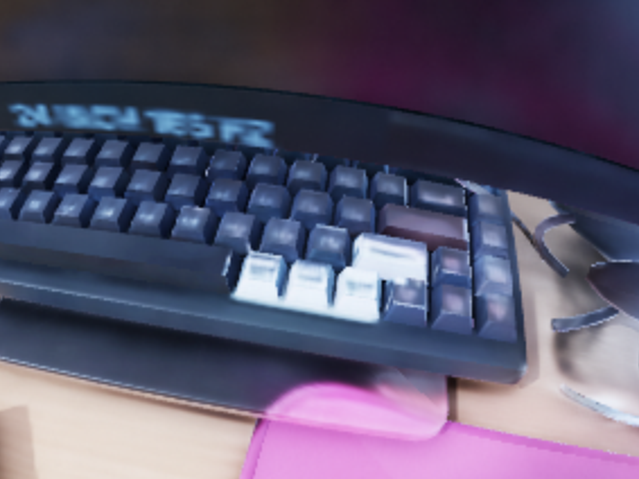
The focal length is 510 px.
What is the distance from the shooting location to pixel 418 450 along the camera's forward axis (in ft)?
0.572

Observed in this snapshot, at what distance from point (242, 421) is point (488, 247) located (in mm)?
125

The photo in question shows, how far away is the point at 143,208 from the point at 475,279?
0.143 m

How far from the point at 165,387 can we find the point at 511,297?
0.140 metres

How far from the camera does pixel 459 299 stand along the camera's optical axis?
0.192 m

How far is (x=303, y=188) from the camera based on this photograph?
22.6cm

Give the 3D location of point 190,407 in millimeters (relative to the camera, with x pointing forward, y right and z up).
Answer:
(180, -49, -64)

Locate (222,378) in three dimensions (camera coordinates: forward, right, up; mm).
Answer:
(180, -36, -51)

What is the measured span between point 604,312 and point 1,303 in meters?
0.280

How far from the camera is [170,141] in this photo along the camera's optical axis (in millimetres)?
239

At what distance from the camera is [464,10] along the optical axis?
98mm

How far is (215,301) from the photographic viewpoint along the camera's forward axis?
0.188m

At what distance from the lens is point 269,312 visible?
18.7cm

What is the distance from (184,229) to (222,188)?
2.7 cm

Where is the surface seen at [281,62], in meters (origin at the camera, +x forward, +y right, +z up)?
(0.112, -0.008, 0.041)

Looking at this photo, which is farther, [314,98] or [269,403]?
[269,403]

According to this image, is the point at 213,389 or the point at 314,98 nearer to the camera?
the point at 314,98

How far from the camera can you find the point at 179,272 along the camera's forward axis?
7.44 inches

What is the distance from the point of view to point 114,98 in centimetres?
12.0

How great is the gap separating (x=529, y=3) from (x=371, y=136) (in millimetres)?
50
